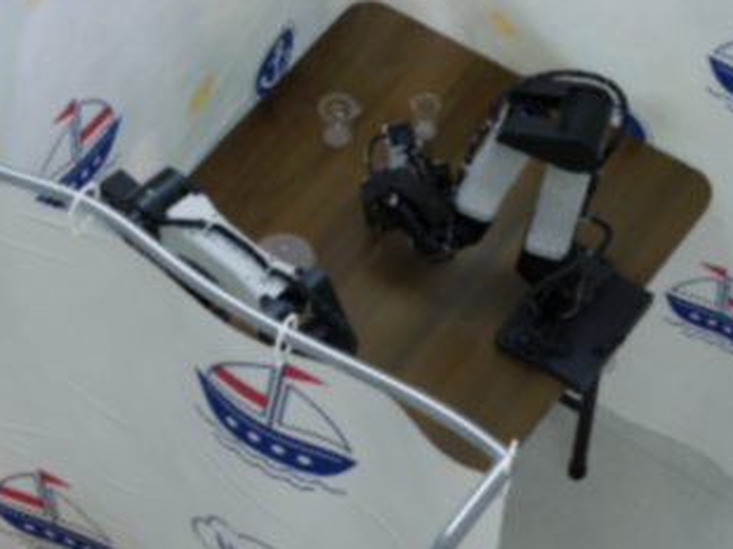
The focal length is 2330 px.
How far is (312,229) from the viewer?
126.09 inches

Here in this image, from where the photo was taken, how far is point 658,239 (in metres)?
3.198

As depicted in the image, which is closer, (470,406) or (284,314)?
(284,314)

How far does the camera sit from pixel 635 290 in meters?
3.128

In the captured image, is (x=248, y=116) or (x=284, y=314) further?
(x=248, y=116)

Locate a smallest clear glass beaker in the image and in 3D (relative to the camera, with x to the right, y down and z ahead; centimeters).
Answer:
(427, 118), at (8.5, -21.6, 325.4)

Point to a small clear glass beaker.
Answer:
(338, 114)

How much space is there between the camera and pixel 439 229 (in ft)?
9.853

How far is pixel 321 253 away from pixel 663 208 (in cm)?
47.6

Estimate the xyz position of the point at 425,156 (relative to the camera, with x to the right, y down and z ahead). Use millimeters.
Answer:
(77, -155, 3076)

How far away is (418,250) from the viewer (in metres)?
3.038

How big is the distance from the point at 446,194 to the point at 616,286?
278mm

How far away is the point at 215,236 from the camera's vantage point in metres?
2.618

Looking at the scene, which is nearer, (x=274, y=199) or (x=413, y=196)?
(x=413, y=196)

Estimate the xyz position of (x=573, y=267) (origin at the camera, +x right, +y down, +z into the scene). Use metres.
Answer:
(0.261, -0.009, 2.953)

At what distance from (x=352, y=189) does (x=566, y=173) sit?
490mm

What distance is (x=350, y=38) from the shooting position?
340.2 cm

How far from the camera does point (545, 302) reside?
306.5 centimetres

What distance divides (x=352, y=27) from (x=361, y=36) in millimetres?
23
